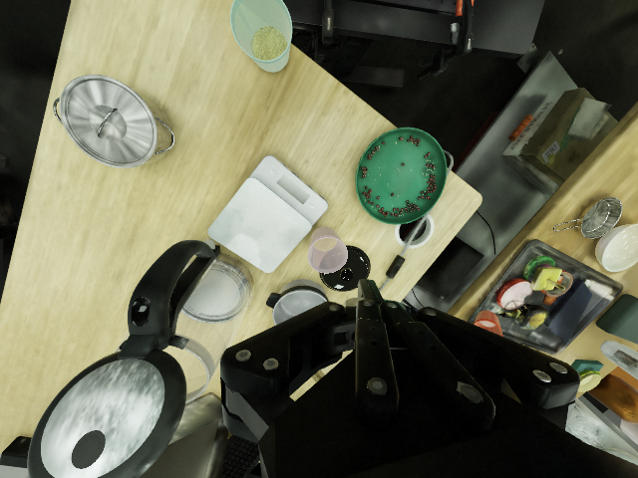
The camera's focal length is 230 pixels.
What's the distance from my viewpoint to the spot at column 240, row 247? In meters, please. About 0.47 meters
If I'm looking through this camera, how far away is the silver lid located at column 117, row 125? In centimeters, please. About 36 centimeters
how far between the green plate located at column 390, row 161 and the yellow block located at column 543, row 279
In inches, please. About 24 inches
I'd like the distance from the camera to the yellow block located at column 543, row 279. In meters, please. About 0.62 meters
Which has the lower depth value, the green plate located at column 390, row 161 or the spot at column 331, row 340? The spot at column 331, row 340
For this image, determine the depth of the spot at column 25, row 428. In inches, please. About 26 inches
